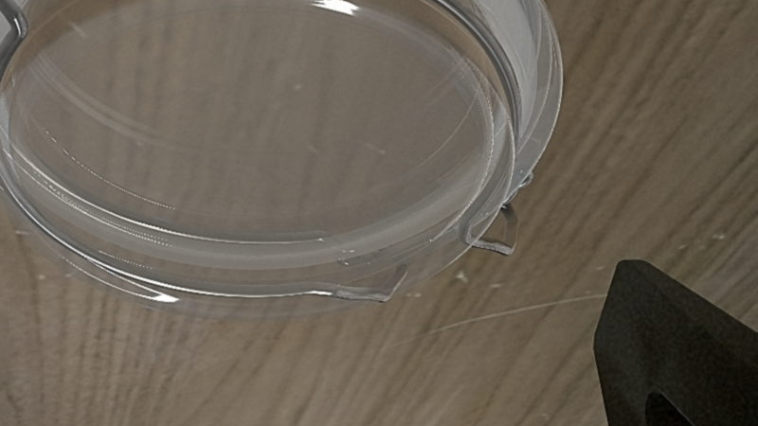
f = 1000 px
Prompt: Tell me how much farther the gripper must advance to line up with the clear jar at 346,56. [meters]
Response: 0.009 m.

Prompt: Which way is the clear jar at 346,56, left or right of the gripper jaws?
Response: Right.

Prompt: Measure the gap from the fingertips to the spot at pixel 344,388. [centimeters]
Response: 25.1 cm.

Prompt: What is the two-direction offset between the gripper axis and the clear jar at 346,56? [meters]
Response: 0.013 m to the right / 0.025 m up.

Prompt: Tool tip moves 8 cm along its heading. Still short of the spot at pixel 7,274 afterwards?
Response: Yes.

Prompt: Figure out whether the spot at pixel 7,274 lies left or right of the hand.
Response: Left.

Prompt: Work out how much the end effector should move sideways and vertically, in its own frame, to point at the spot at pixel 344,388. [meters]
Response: 0.033 m to the right / 0.195 m down.

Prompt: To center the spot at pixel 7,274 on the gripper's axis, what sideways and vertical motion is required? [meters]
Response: 0.071 m to the left / 0.125 m down.

